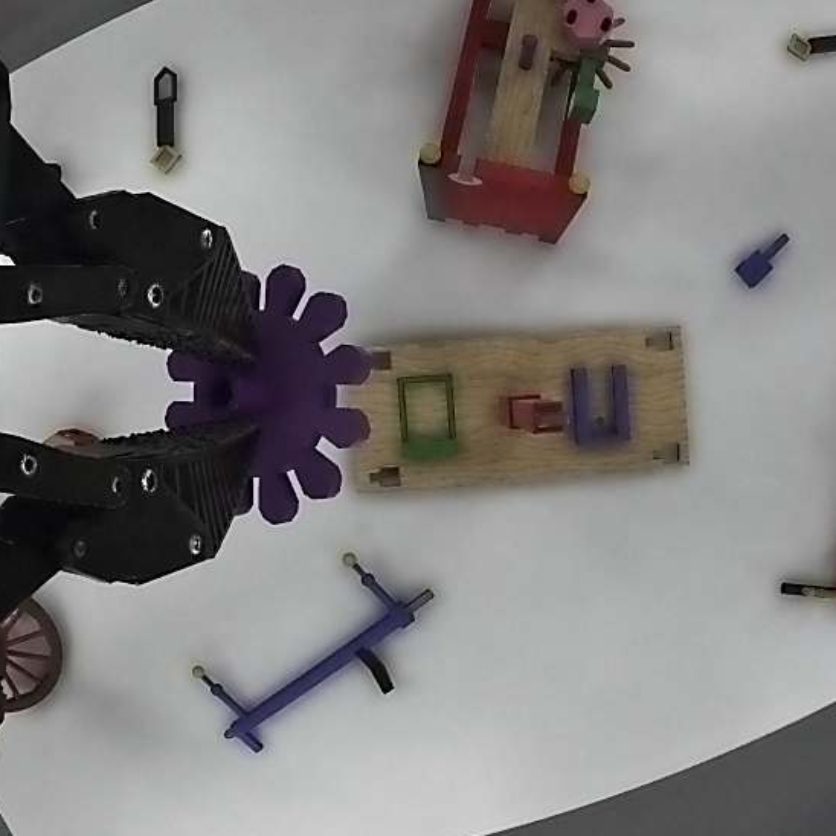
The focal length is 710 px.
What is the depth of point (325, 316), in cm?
19.6
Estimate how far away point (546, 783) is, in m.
0.398
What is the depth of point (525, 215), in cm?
34.4
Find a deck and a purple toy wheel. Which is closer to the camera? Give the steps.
Deck: pixel (563, 417), depth ≈ 25.7 cm
Purple toy wheel: pixel (298, 357), depth ≈ 20.0 cm
Comparison: 20.0 < 25.7
Answer: purple toy wheel
